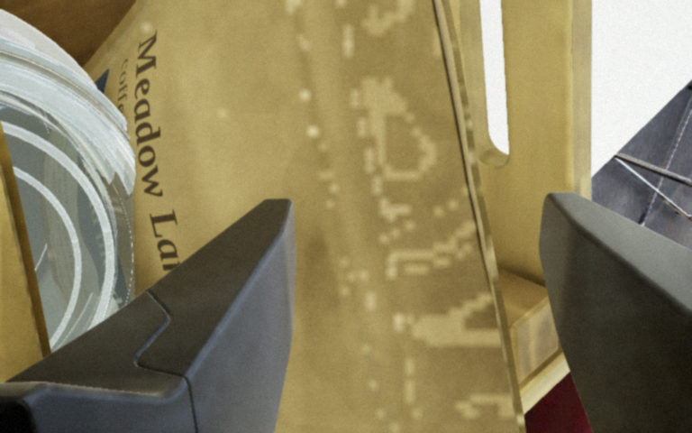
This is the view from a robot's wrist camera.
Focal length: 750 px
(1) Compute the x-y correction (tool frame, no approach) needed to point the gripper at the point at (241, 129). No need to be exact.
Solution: In its own frame, the gripper should go toward the point at (241, 129) by 3 centimetres left and 0 centimetres up.
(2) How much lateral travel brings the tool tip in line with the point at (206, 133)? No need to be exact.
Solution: The horizontal offset in the image from the tool tip to the point at (206, 133) is 4 centimetres left.
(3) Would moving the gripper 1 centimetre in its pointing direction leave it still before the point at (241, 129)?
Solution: Yes.
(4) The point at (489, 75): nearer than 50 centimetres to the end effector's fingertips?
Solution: Yes.
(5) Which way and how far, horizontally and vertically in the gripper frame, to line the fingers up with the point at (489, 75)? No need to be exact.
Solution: The in-plane displacement from the gripper axis to the point at (489, 75) amounts to 6 centimetres right and 7 centimetres down.
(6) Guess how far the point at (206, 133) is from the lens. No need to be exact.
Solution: In camera coordinates, the point at (206, 133) has a depth of 15 centimetres.
